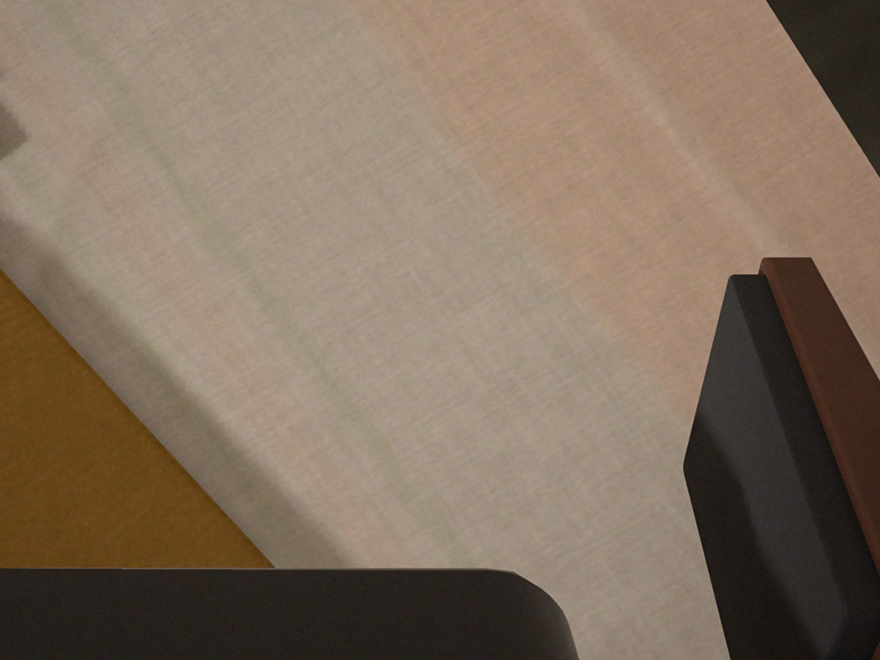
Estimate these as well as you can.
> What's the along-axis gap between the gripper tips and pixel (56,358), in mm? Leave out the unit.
238
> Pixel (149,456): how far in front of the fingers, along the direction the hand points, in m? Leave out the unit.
0.21
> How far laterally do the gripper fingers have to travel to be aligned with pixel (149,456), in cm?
left by 7
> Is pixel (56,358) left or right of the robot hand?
left
